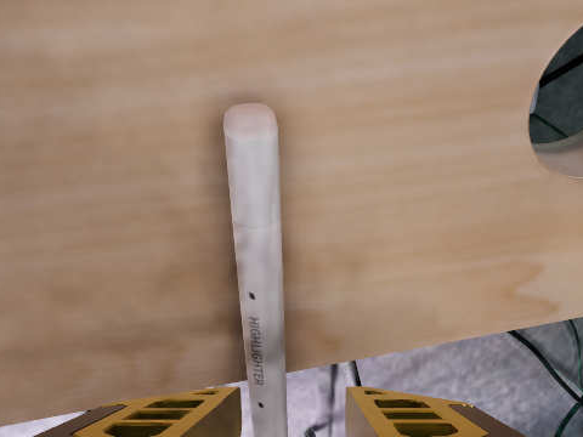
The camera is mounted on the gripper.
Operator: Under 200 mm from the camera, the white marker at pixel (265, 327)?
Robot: Yes
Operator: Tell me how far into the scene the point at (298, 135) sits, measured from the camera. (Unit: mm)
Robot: 130
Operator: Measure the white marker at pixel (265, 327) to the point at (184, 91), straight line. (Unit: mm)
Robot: 69
